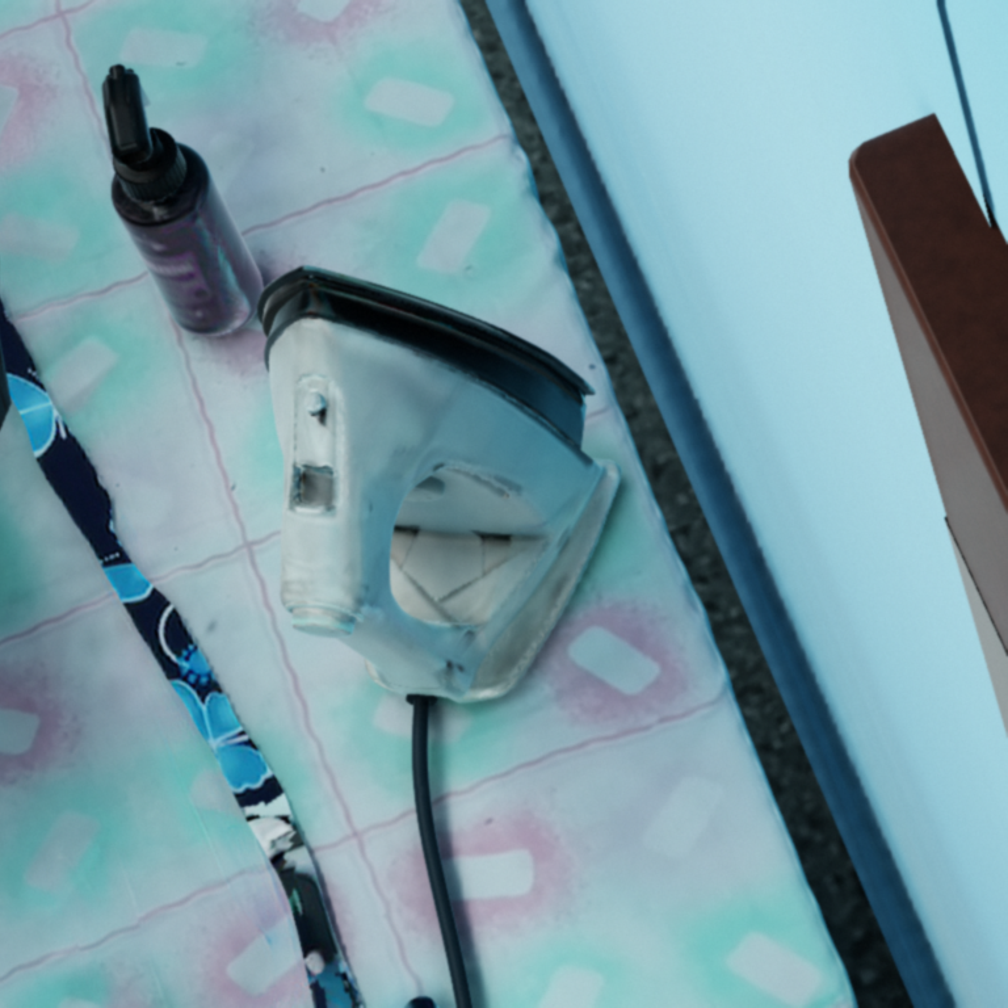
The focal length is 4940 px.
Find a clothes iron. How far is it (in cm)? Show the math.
Pixel: (488, 532)
Edge pixels: (345, 644), (467, 315)
Size in pixels = √((467 − 345)² + (644 − 315)²) = 351 px
Physical size ≈ 13.8 cm
Depth = focal length × physical size ÷ size in pixels = 4940 × 13.8 ÷ 351 = 194.2 cm
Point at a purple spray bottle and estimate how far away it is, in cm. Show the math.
Pixel: (205, 242)
Edge pixels: (145, 266), (234, 222)
Size in pixels = √((234 − 145)² + (266 − 222)²) = 99 px
Physical size ≈ 4.3 cm
Depth = focal length × physical size ÷ size in pixels = 4940 × 4.3 ÷ 99 = 214.6 cm
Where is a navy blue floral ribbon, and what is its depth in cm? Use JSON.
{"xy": [223, 740], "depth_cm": 210.4}
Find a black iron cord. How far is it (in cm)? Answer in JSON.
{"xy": [440, 898], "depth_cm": 203.1}
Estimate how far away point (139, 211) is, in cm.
212.1
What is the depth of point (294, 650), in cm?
212.1
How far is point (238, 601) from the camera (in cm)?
213.9
